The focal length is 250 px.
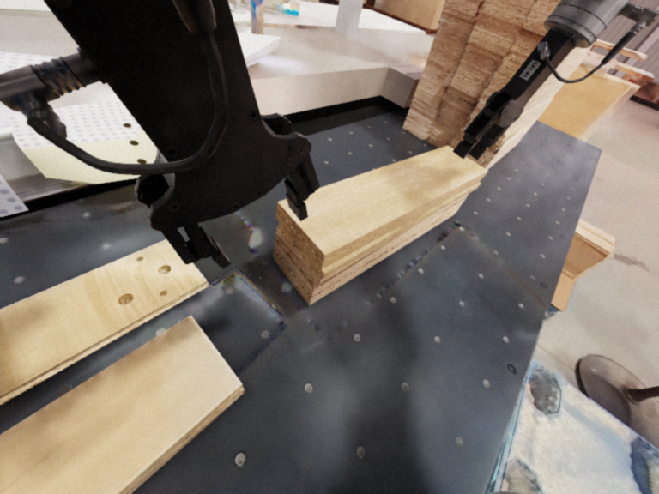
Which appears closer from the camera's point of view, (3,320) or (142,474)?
(142,474)

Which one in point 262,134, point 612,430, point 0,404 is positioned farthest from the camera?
point 612,430

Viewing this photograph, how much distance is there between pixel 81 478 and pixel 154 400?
5.5cm

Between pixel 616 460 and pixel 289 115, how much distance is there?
5.765ft

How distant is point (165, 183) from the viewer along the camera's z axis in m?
0.127

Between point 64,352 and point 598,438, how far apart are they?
1.739 m

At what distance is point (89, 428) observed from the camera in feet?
0.635

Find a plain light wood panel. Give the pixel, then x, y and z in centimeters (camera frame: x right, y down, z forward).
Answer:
(148, 412), at (-14.6, 13.5, 20.6)

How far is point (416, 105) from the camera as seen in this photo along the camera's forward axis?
714 millimetres

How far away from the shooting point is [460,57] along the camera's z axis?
59.8 cm

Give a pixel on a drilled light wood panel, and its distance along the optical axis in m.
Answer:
(49,326), 0.252 m

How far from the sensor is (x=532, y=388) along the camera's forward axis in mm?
1264

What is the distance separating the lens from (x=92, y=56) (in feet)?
0.223

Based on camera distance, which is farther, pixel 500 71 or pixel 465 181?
pixel 500 71

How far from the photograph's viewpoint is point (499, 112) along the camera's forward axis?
0.307 metres

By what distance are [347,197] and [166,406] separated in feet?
0.894

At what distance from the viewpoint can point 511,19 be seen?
505 mm

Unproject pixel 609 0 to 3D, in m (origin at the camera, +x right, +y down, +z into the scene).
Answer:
(0.271, -0.238, 0.245)

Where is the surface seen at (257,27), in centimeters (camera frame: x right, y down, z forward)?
(-19.0, -58.4, 67.4)
